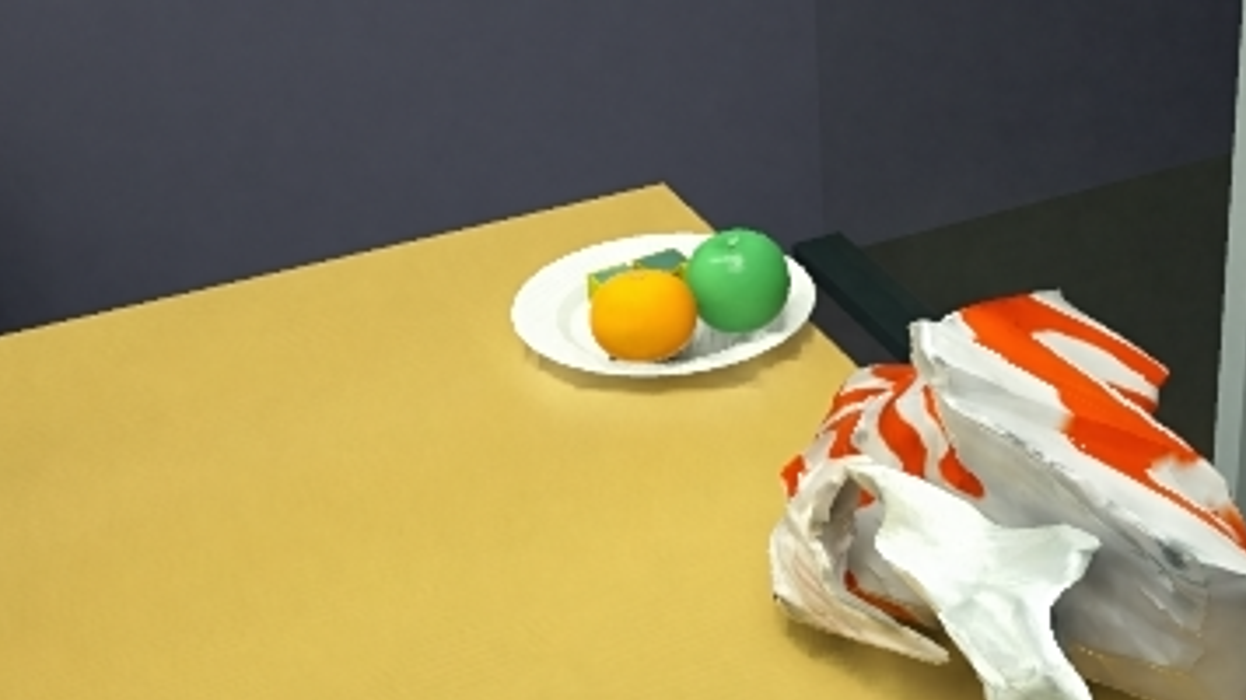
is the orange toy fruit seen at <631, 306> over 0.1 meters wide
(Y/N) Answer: N
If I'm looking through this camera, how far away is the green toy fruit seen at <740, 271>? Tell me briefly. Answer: 1.46 meters, roughly.
